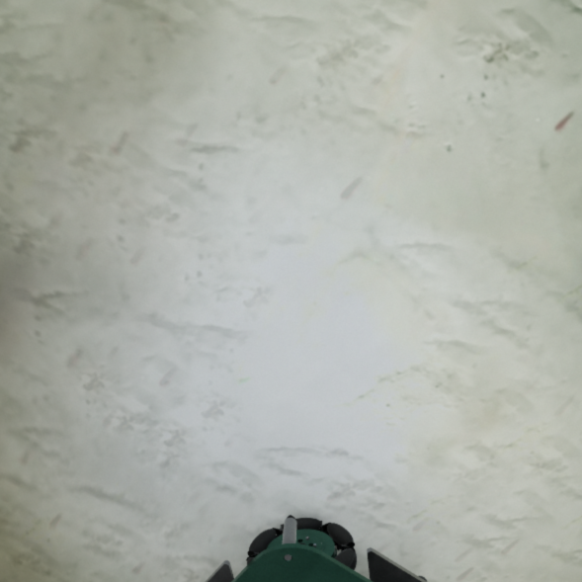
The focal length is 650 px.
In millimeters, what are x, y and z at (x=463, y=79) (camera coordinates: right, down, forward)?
(253, -321, 910)

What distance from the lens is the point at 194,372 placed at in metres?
1.050

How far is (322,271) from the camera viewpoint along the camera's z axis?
39.25 inches

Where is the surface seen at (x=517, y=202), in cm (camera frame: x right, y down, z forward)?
(34.7, -14.4, 95.3)

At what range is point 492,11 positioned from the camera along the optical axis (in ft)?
2.887

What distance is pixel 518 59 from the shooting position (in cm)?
89.7

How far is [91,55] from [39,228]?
28.8cm

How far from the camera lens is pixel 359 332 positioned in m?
1.020

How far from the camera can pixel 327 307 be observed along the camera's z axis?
39.83 inches

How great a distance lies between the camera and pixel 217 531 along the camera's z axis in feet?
3.712

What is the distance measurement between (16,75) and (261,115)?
0.400 metres

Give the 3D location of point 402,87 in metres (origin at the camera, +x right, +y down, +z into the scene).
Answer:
(0.162, -0.304, 0.919)

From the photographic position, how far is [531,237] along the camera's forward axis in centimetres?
96.6

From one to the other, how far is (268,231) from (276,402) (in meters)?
0.285

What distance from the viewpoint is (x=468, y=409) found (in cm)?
104.6
